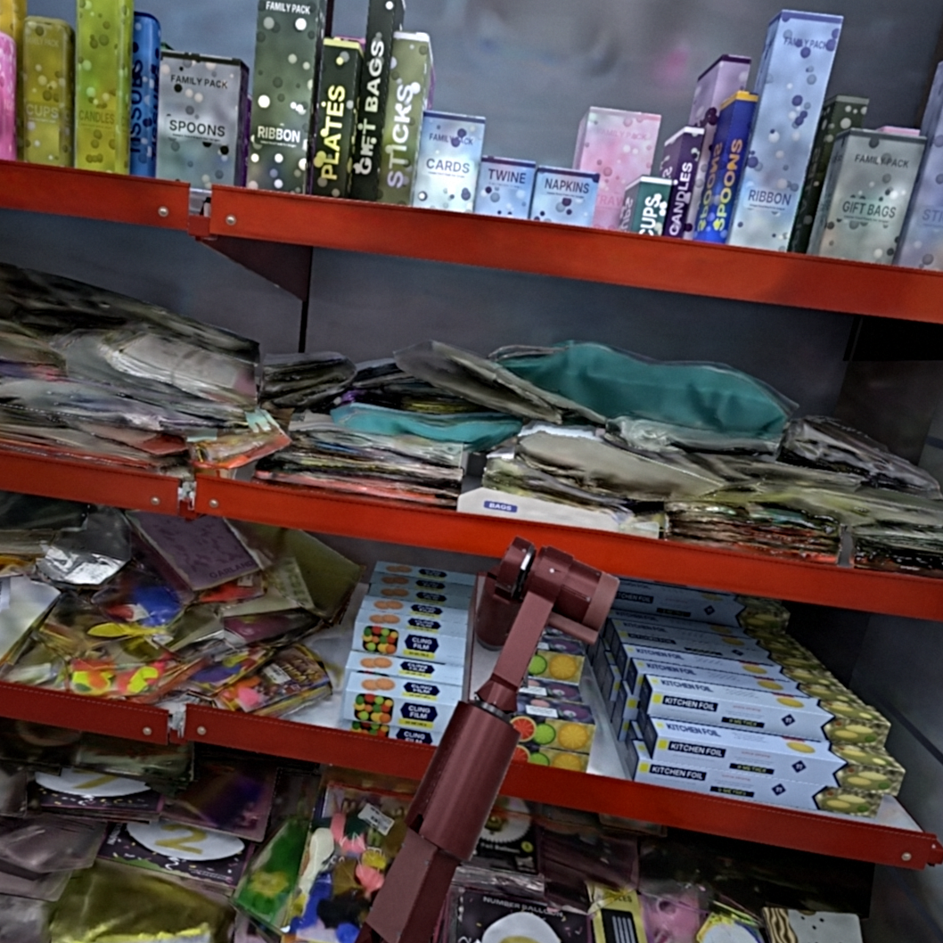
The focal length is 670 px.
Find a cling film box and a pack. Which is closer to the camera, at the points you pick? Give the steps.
Cling film box: at (378, 708), depth ≈ 87.0 cm
Pack: at (718, 74), depth ≈ 73.5 cm
Comparison: 73.5 < 87.0
Closer to the camera: pack
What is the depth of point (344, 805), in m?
1.031
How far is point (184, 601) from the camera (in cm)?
102.1
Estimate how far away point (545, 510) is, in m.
0.800
